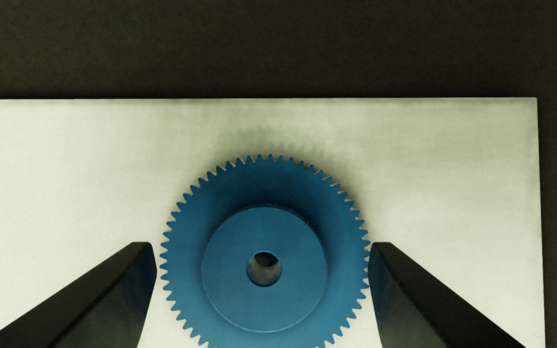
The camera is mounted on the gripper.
camera range to the surface at column 150, row 185 = 4.3 inches
distance from camera to the surface at column 266, row 287 = 3.5 inches
camera depth of the surface at column 2, row 266 = 4.3 inches
